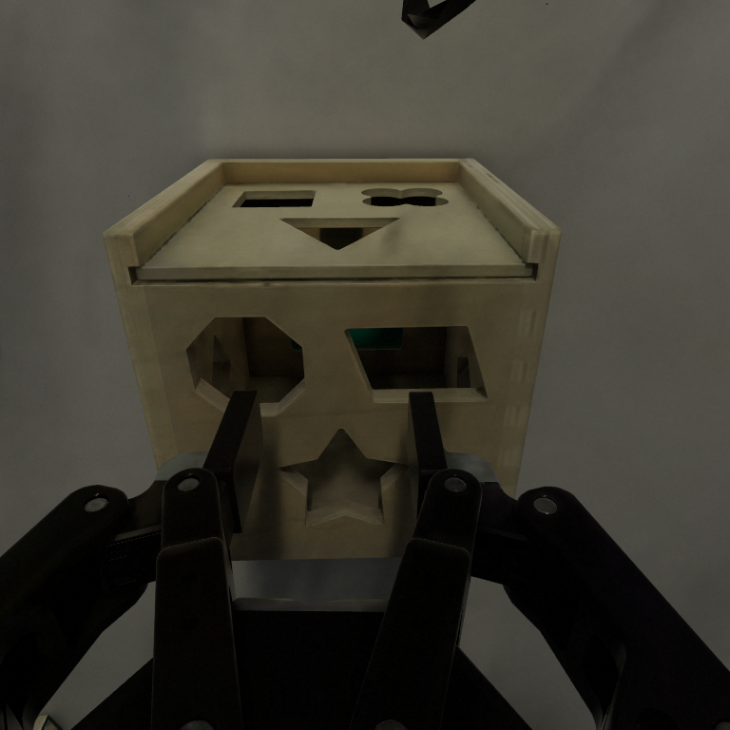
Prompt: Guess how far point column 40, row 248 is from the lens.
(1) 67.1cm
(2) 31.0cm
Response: (2) 31.0cm

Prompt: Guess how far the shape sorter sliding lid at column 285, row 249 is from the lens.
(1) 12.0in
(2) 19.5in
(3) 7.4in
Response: (3) 7.4in

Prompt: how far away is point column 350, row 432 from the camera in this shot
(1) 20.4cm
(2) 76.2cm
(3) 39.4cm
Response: (1) 20.4cm

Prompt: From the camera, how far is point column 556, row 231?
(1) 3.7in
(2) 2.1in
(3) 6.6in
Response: (3) 6.6in

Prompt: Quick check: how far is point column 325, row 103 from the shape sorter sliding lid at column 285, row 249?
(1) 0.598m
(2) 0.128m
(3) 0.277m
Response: (2) 0.128m

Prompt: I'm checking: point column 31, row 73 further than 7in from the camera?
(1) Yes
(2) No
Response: (1) Yes

